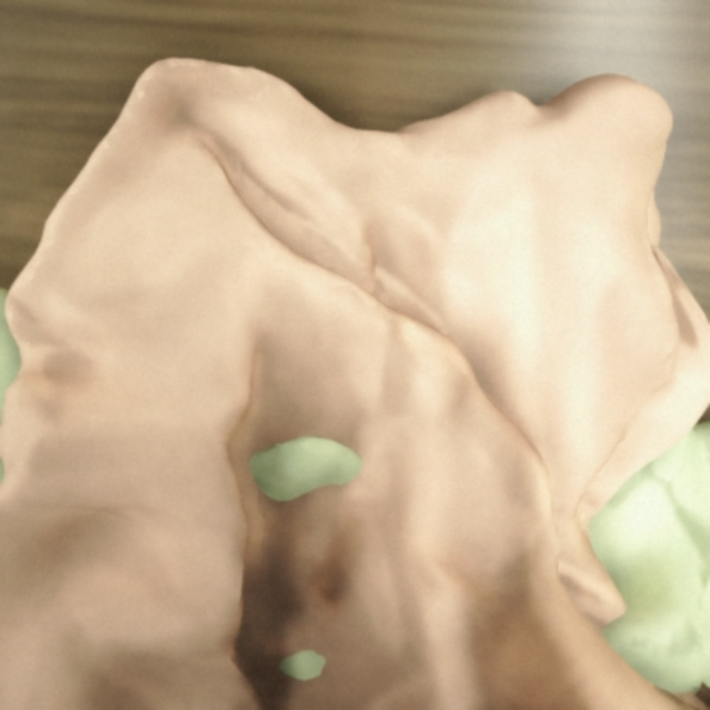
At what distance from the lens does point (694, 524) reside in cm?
18.3

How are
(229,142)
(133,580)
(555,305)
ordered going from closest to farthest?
(133,580), (555,305), (229,142)

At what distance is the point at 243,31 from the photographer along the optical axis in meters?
0.20

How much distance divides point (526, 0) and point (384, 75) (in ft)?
0.15

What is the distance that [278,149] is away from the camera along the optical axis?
7.11 inches

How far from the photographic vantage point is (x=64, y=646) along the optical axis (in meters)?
0.13

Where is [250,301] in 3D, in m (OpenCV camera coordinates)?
(-0.022, -0.011, 0.145)

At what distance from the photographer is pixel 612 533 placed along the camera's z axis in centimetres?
18.1

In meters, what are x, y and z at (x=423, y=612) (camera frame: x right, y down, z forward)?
(0.014, 0.052, 0.139)

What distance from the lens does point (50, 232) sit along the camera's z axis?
0.17m

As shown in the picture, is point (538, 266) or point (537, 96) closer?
point (538, 266)

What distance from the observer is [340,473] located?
0.15 m

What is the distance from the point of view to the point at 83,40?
204mm

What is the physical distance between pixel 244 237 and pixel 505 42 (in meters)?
0.10

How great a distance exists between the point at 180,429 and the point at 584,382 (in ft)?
0.30

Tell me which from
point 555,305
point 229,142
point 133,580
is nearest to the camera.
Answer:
point 133,580

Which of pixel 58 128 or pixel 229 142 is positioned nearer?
pixel 229 142

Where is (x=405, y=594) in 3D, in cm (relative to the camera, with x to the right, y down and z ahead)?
(1.1, 5.0, 14.3)

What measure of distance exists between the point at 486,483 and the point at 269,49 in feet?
0.46

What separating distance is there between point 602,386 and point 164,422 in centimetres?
9.7

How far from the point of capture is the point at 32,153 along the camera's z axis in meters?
0.21

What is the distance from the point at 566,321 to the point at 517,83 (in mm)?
81

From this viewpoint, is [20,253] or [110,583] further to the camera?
[20,253]
